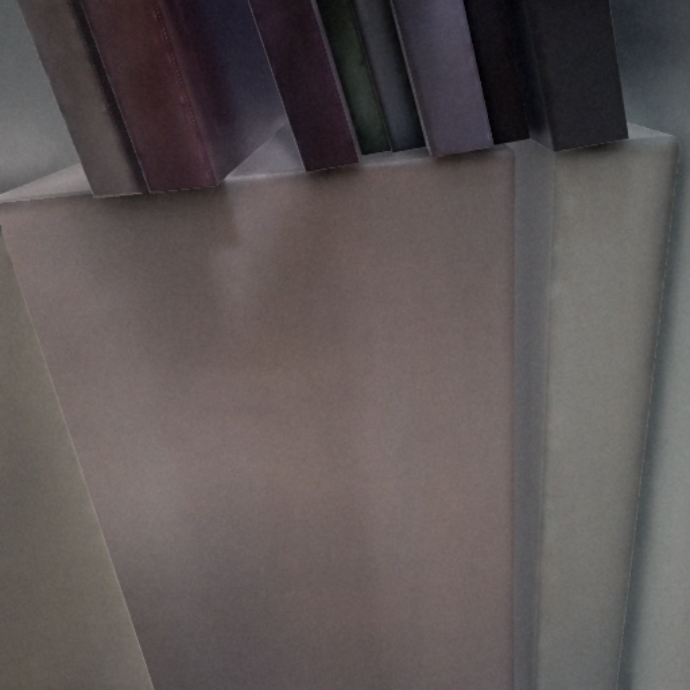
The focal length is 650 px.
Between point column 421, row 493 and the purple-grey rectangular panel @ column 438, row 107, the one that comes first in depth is the purple-grey rectangular panel @ column 438, row 107.
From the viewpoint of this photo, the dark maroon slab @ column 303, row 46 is 0.128m away.
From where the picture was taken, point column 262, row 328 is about 0.158m away.
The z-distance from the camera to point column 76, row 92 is 0.128m.
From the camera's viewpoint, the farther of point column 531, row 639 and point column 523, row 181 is point column 531, row 639.
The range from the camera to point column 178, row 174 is 0.134m.
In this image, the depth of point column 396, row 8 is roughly 0.127m.
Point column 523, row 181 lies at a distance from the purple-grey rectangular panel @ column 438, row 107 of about 0.043m.
